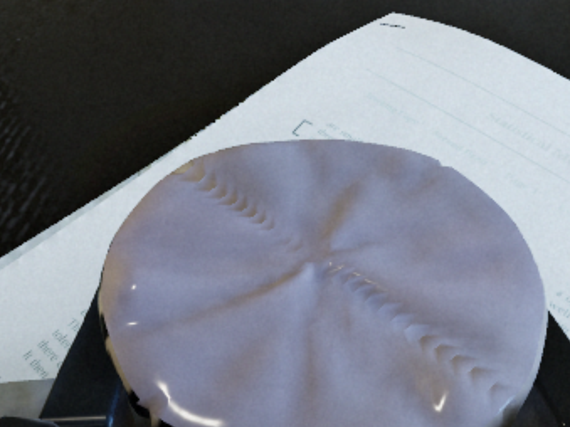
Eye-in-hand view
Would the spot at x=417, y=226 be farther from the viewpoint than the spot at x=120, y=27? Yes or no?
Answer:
no
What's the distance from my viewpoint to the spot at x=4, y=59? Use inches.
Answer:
approximately 9.9 inches
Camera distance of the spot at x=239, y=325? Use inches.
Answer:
approximately 2.8 inches
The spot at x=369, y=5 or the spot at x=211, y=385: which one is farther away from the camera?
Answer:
the spot at x=369, y=5
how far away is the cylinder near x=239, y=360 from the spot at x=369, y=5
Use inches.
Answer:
approximately 9.0 inches
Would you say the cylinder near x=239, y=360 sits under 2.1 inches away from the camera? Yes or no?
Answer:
no
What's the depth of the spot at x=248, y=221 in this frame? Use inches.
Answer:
approximately 3.2 inches
